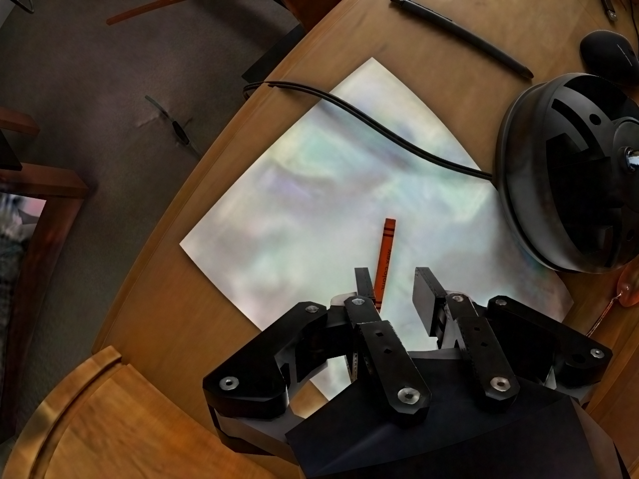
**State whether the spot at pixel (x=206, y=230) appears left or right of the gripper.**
My answer: left.

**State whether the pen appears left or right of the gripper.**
My answer: right.

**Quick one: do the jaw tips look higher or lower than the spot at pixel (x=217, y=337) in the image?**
In the image, the jaw tips appear higher than the spot at pixel (x=217, y=337).

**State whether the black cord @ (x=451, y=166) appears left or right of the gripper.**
My answer: right.

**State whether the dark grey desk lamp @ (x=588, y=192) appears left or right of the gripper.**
My answer: right.

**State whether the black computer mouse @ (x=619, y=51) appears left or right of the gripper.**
My answer: right.

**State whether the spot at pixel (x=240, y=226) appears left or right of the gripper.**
My answer: left.

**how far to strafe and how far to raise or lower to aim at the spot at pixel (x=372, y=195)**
3 millimetres left and 37 millimetres up, roughly.

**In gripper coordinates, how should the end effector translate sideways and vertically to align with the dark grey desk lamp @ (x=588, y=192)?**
It's 155 millimetres right and 56 millimetres up.

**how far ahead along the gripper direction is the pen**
Roughly 100 millimetres.

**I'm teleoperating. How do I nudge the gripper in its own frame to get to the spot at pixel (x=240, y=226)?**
Go 102 millimetres left, 13 millimetres up and 72 millimetres forward.

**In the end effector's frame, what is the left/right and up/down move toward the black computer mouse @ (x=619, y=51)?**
It's 261 millimetres right and 203 millimetres up.

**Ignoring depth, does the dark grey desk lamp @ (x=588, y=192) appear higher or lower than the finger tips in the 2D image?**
In the 2D image, the dark grey desk lamp @ (x=588, y=192) appears higher than the finger tips.

